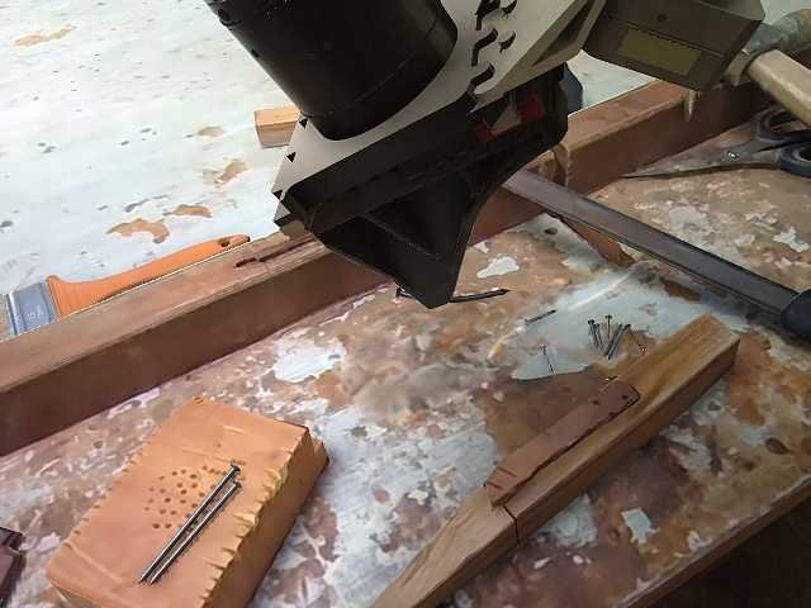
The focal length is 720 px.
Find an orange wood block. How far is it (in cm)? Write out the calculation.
Pixel: (245, 560)
Endpoints: (126, 464), (264, 577)
Apparent span = √((264 − 126)² + (577 − 464)²) = 178 px
Actual span ≈ 8.0 cm
Distance from the camera = focal length × actual span ÷ apparent span = 720 × 8.0 ÷ 178 = 32.4 cm
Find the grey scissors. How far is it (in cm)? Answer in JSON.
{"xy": [787, 148], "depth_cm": 50.0}
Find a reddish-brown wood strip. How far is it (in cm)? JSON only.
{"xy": [525, 461], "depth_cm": 31.6}
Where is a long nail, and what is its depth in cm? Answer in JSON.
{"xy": [183, 546], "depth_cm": 29.1}
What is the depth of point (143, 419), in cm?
39.4
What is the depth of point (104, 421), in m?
0.40
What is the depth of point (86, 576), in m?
0.29
